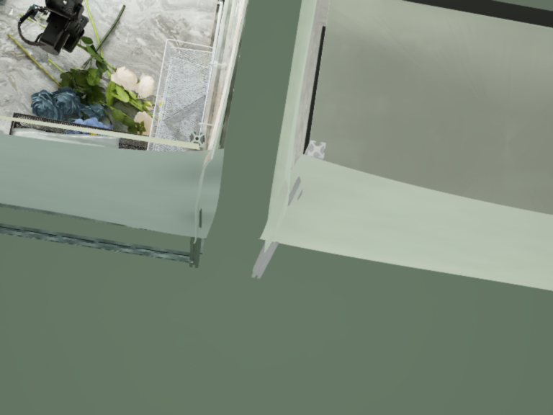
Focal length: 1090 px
- How far are the dusty blue flower at column 60, row 107 and the white peony stem at column 132, row 82 from each other?
- Somewhere around 23 centimeters.
- Tell me how far it is between the white wire tiered basket at column 207, row 96 and pixel column 102, row 88.
- Looks like 53 centimeters.
- Say how far pixel column 93, row 73 is from pixel column 124, row 73.
- Approximately 19 centimeters.
- please estimate depth for pixel column 102, row 88
- Its depth is about 301 centimeters.
- Work out how far the white wire tiered basket at column 207, row 96 is from the camera's viewpoint.
- Estimated at 258 centimeters.
- Now find how far pixel column 78, row 245 is from pixel column 225, row 45.
- Roughly 119 centimeters in a straight line.
- Tell me how far into the scene the white peony stem at column 132, row 82 sits, measured from the camera.
- About 283 centimeters.
